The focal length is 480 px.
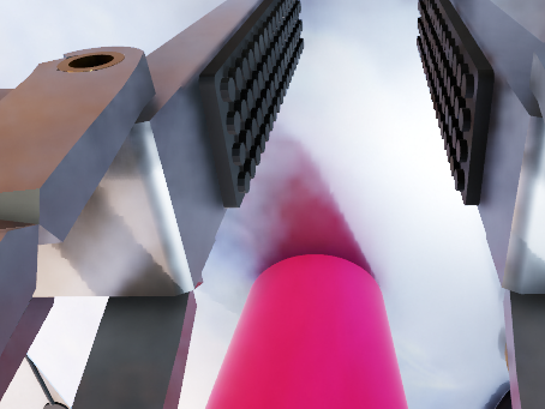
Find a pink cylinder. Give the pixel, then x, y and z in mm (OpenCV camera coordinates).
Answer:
[321,368], at (15, 45, 141)

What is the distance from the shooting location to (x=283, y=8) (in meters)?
0.098

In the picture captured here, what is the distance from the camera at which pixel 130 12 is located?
0.497 feet

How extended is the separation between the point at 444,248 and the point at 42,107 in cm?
16.8

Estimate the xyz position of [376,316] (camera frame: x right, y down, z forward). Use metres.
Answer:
(0.038, 0.039, 0.171)

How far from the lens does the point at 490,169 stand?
0.057m

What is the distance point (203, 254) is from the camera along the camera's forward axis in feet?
0.209

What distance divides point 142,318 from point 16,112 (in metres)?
0.028

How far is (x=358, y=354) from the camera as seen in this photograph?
0.487 feet

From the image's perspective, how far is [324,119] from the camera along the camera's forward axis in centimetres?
16.1

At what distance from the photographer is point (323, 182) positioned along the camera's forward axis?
0.574 feet

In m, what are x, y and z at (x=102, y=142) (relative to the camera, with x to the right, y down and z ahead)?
(-0.012, -0.005, 0.040)

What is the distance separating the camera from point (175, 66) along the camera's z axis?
0.061 m
